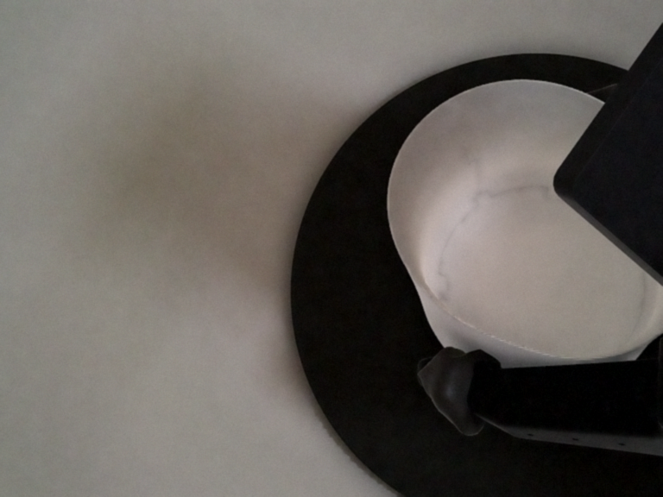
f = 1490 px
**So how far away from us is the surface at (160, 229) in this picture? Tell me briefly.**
I'd say 38.7 centimeters.

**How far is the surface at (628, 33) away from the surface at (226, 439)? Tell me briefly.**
About 14.6 centimeters, straight-line.

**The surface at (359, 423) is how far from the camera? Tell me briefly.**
Its depth is about 36.6 centimeters.

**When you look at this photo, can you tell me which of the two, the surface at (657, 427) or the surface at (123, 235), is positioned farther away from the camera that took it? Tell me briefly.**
That's the surface at (123, 235).

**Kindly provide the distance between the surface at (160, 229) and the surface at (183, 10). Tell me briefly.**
About 6.0 centimeters, straight-line.

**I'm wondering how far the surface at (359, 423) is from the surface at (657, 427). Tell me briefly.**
roughly 9.9 centimeters

